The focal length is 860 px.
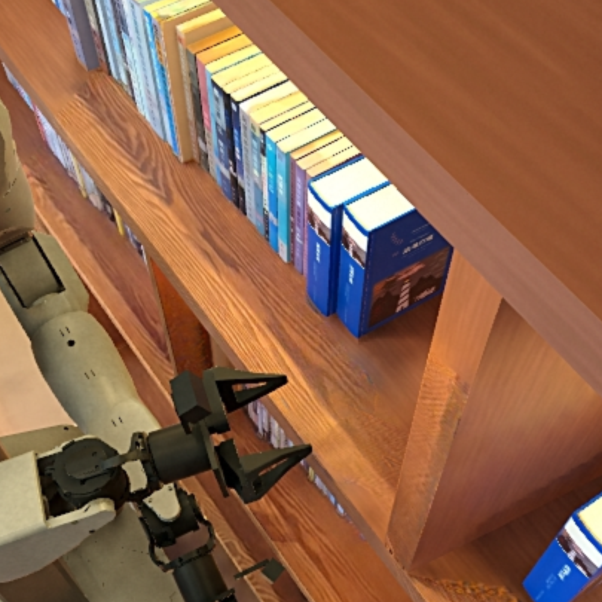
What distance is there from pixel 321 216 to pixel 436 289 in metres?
0.231

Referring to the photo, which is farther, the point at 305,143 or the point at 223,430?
the point at 305,143

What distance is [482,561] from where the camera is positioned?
0.943 m

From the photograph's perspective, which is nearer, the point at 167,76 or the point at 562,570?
the point at 562,570

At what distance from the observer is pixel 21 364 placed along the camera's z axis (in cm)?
250.8

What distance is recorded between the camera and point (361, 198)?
3.206 feet

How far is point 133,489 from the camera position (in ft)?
3.587

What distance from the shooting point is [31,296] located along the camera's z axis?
1.247 meters

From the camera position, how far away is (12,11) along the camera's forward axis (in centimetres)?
149.5

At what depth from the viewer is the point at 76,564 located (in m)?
1.915

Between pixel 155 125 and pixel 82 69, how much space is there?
0.645ft

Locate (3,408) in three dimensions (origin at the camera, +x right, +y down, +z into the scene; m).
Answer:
(-0.828, 0.300, 2.426)

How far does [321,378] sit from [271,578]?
0.268 meters

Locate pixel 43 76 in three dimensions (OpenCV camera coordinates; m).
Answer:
(-0.403, -0.351, 1.403)

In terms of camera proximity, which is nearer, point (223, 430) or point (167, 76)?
point (223, 430)

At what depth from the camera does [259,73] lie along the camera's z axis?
109.7 centimetres

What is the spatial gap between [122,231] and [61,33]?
0.554 meters

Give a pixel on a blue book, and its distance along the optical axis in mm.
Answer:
[578, 555], 778 mm
